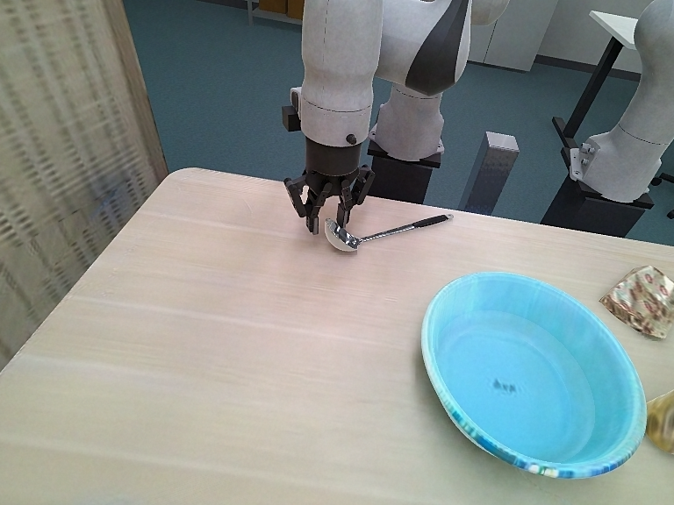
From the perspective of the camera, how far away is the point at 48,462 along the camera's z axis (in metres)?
0.429

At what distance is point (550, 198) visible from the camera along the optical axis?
216.2 cm

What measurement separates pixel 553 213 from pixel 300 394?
33.85 inches

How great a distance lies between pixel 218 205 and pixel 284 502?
498 millimetres

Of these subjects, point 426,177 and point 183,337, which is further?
point 426,177

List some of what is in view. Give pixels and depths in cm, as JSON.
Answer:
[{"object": "ladle", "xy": [337, 241], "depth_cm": 63.1}, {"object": "blue basin", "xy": [563, 376], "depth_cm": 49.3}]

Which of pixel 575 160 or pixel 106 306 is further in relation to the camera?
pixel 575 160

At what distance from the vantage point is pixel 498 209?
80.71 inches

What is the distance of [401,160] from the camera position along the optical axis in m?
0.897

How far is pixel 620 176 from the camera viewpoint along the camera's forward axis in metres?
0.812

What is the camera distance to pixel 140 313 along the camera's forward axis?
0.562 metres

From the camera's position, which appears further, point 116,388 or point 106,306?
point 106,306

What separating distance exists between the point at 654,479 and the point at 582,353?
158 mm

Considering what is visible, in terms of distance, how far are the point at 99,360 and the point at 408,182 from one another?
0.686m

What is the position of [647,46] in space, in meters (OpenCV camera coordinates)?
(0.563, -0.375, 0.660)

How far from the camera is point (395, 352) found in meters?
0.540

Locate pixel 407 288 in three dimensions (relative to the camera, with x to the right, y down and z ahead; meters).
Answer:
(0.115, 0.057, 0.625)

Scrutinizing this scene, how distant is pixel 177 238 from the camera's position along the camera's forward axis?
66.7cm
